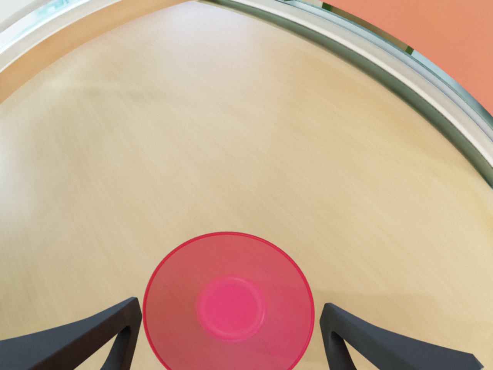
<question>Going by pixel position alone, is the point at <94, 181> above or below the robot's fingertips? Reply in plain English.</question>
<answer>The point at <94, 181> appears above the robot's fingertips in the image.</answer>
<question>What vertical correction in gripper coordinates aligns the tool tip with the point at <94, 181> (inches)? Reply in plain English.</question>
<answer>The up/down offset of the point at <94, 181> from the tool axis, in the end effector's frame, is 1.5 inches up.</answer>
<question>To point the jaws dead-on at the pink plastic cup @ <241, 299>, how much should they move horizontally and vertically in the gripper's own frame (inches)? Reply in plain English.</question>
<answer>To line the gripper up with the pink plastic cup @ <241, 299> in its own frame, it should move 0.2 inches right and 1.6 inches down.</answer>
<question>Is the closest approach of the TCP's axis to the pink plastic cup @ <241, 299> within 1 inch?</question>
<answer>No</answer>
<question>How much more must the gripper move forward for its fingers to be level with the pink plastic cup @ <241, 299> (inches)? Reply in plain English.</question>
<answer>Along the gripper's pointing direction, the pink plastic cup @ <241, 299> lies ahead of the fingertips by 2.3 inches.</answer>
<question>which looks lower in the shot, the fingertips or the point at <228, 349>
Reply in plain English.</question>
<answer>In the shot, the point at <228, 349> appears lower than the fingertips.</answer>
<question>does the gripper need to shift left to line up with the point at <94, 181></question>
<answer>Yes</answer>
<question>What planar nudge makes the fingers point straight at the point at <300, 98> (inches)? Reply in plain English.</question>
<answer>For a straight-on approach to the point at <300, 98>, shift the end effector 3.4 inches right and 5.1 inches up.</answer>
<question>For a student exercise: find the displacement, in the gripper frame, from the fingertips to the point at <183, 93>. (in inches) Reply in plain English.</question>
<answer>Relative to the jaws and in their own frame, the point at <183, 93> is 2.6 inches left, 5.3 inches up and 8.5 inches forward.</answer>
